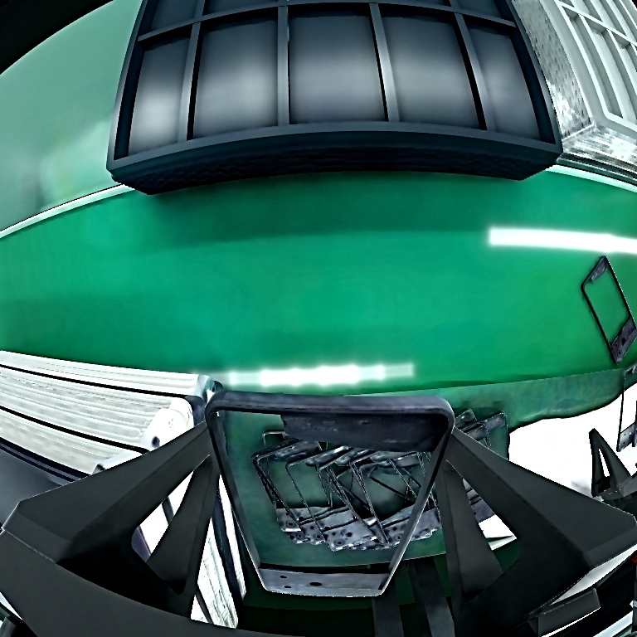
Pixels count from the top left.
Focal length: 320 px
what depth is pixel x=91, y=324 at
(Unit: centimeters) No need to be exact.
38 cm
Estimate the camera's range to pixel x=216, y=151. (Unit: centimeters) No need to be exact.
26 cm
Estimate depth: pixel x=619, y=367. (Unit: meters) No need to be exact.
0.36 m
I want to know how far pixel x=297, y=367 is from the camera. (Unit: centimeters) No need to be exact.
37 cm
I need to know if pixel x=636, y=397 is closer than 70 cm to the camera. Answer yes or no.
yes
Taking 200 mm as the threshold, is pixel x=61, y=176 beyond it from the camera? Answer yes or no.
yes
